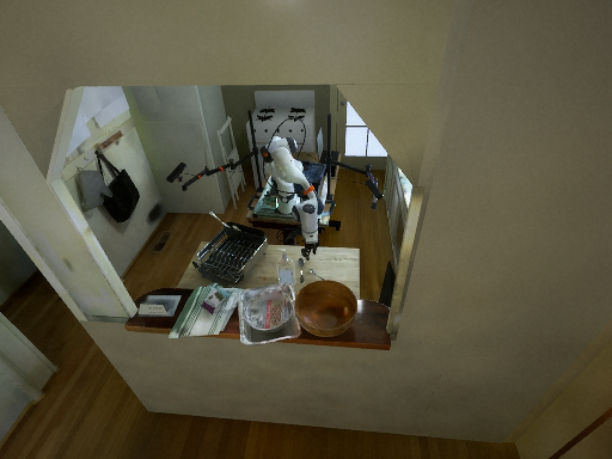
Determine the distance from the aluminum foil tray at (x=264, y=337) to the dark grey utensil holder at (x=245, y=231). Roughly is fine. Write numbers in words.
Answer: eighty-four centimetres
Determine the distance from the green white striped towel at (x=194, y=317) to the wooden bowl at (x=330, y=300). Roughly is fine. Write numbers in words.
Answer: sixty-five centimetres
Determine the distance from the dish rack at (x=210, y=244) to the papers at (x=147, y=310). Roughly is fine. Write numbers in words.
Answer: fifty-eight centimetres
Determine the distance from point (x=140, y=338) to point (x=448, y=146). Roughly is fine. Write numbers in words.
Answer: one hundred sixty-seven centimetres
Determine the distance from point (x=470, y=435) to point (x=140, y=390). Roughly is fine. Write numbers in words.
Answer: two hundred seven centimetres
Determine the distance from point (x=520, y=225) to point (x=26, y=111). Roughly is fine. Write numbers in words.
Answer: one hundred fifty-three centimetres
Where along the depth axis is the aluminum foil tray at (x=264, y=337), counting from the camera? Roughly is fine. Write numbers in words.
Answer: one hundred fifty centimetres
